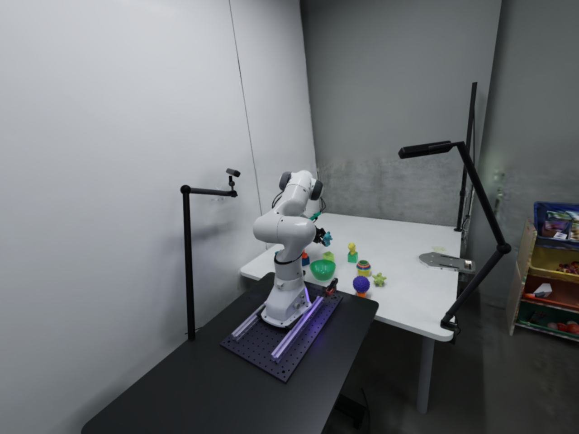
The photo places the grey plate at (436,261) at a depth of 1.47 metres.
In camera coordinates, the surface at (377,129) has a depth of 2.02 metres.
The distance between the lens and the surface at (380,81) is 1.89 metres.
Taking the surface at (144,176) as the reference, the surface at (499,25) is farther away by 0.41 metres.
